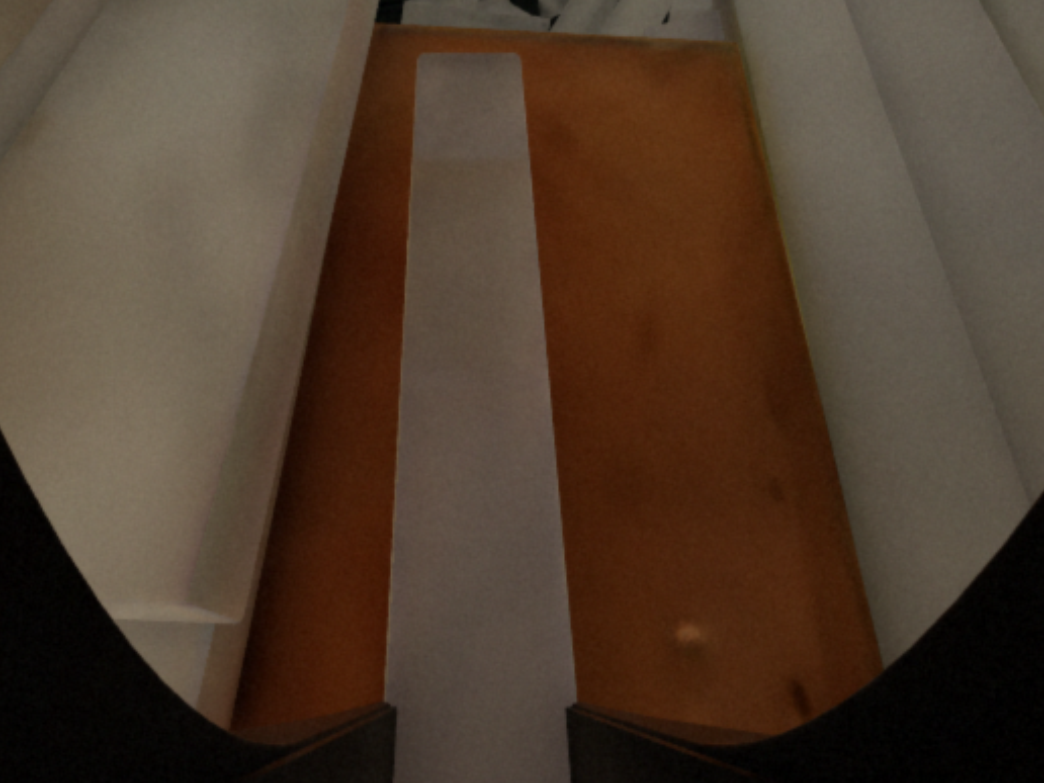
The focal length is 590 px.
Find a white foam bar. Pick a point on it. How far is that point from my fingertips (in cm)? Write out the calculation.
Where the fingertips would meet: pixel (473, 727), depth: about 9.9 cm
White foam bar: pixel (452, 537), depth: about 10.1 cm
Ahead = object depth - fingertip depth = 10.1 - 9.9 = 0.2 cm
Right of the fingertips: about -0.4 cm
Down from the fingertips: about -3.2 cm
Distance = sqrt(ahead^2 + right^2 + down^2) = sqrt(0.2^2 + (-0.4)^2 + (-3.2)^2) = 3.2 cm
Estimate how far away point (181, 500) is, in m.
0.122
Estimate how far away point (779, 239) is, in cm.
23.8
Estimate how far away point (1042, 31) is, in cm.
35.8
